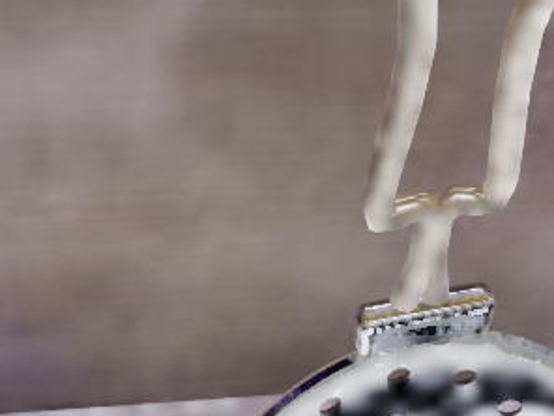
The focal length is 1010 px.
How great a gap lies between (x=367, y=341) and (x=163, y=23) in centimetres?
6.3

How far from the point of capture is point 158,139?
0.487 feet

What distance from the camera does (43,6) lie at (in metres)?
0.13

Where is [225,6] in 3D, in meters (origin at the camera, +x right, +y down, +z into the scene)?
(-0.007, -0.026, 0.131)

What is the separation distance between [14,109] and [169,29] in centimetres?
2.6

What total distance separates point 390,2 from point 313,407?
0.06 metres

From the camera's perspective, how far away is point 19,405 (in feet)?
0.65

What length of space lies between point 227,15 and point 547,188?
0.06 m

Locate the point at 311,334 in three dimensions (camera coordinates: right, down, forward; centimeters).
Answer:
(0.6, 2.3, 18.7)

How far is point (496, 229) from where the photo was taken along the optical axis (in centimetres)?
16.8

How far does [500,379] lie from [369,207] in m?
0.04

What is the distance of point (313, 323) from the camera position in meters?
0.18

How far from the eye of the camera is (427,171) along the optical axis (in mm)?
157

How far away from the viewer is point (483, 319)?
88mm

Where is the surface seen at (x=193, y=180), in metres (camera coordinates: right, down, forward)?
(-0.013, -0.004, 0.155)

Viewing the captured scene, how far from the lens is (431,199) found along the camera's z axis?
0.252 feet

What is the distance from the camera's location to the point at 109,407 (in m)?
0.20
